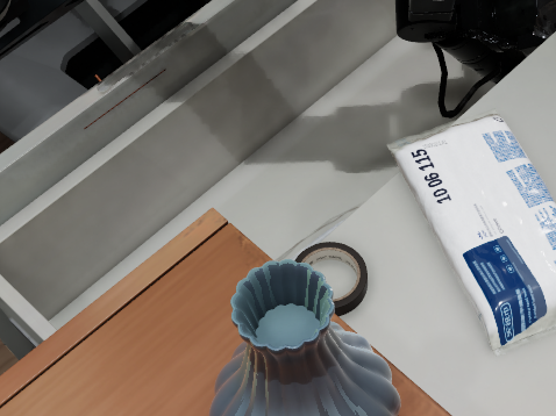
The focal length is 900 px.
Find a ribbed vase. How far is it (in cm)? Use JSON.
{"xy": [316, 414], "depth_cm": 42.9}
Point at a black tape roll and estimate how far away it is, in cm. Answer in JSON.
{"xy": [336, 253], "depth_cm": 73.9}
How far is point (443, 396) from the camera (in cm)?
68.6
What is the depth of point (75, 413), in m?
0.531
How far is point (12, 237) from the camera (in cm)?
84.4
